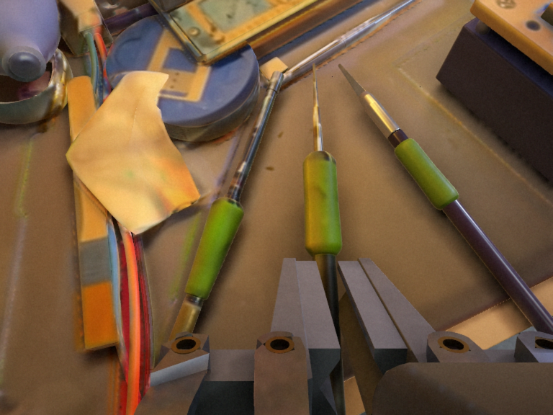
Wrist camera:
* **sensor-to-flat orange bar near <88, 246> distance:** 0.16 metres
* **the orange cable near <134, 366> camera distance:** 0.13 metres
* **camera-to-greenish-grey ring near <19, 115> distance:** 0.18 metres
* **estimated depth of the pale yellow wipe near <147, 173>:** 0.17 metres
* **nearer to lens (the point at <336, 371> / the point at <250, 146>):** The point at <336, 371>
